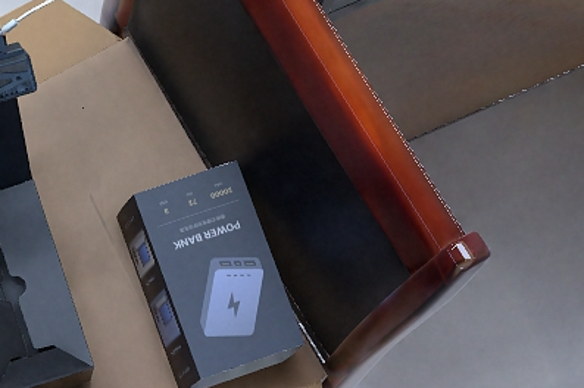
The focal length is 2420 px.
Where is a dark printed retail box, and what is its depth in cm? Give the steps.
Location: (221, 263)
Edges: (174, 181), (244, 374)
Size in pixels = sqrt((244 - 174)^2 + (374 - 181)^2) = 205 px
Actual size: about 19.0 cm
Distance = focal length * actual size / size in pixels = 2420 * 19.0 / 205 = 224.3 cm
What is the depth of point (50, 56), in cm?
224.9
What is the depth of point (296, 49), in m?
1.929
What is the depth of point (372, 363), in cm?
216.0
